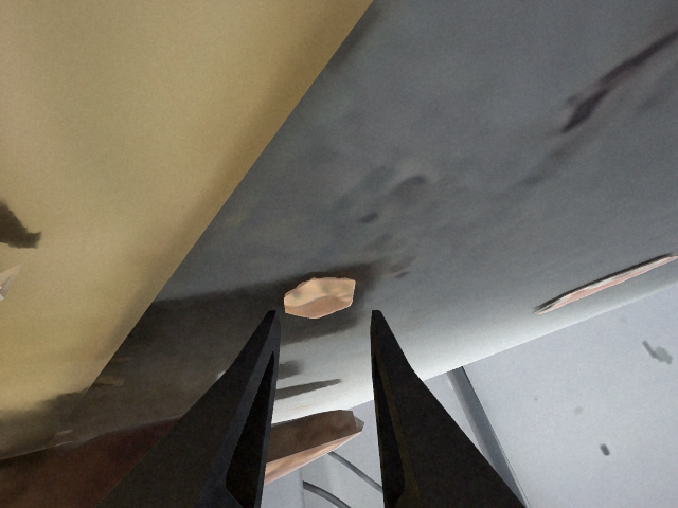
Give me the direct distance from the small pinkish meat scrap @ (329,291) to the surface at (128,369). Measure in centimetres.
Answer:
I get 10.6 cm.
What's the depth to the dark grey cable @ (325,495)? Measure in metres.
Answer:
0.750 m or so.
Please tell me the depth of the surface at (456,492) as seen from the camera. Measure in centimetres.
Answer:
Its depth is about 6.4 cm.
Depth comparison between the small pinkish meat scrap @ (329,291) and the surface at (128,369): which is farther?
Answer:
I'd go with the surface at (128,369).
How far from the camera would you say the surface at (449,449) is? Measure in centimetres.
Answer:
Approximately 7.3 cm.
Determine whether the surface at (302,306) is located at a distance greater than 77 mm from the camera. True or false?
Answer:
true
